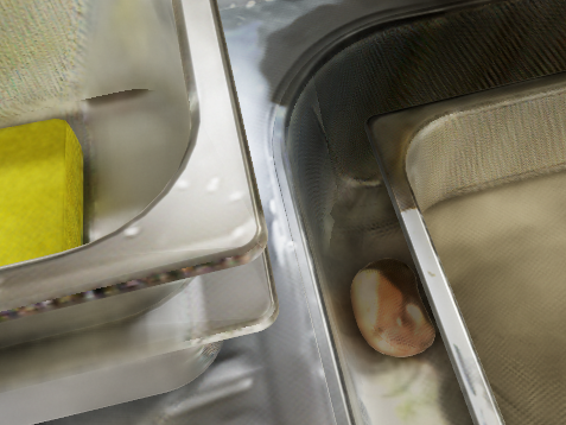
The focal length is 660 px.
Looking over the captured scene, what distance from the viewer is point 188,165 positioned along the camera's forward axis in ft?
0.51

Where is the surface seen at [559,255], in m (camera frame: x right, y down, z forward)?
(0.174, 0.027, 0.409)

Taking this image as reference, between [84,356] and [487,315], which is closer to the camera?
[84,356]

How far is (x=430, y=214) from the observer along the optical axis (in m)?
0.44

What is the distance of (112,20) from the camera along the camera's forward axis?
0.27 meters

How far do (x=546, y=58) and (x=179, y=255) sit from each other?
355 mm

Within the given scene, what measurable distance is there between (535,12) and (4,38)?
0.29 meters

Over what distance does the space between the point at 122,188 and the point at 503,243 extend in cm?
25.3

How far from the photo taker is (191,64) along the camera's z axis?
175 mm

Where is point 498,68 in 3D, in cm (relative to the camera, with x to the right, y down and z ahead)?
(13.9, -9.3, 42.0)

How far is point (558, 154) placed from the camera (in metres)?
0.43

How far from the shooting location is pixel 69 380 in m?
0.23

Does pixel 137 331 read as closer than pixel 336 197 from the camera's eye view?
Yes

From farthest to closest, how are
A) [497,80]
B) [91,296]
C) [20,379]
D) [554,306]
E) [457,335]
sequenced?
[497,80]
[554,306]
[457,335]
[20,379]
[91,296]

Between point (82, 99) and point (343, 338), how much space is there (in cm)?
20.0

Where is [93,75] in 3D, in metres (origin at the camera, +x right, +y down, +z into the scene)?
(-0.083, -0.060, 0.292)

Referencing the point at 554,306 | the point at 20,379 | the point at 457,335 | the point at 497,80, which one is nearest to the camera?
the point at 20,379

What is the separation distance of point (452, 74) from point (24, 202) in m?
0.28

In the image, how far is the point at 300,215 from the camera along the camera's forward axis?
31.7cm

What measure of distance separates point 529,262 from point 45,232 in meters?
0.29

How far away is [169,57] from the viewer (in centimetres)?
27.7

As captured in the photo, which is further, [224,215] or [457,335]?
[457,335]

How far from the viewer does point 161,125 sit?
29.4cm
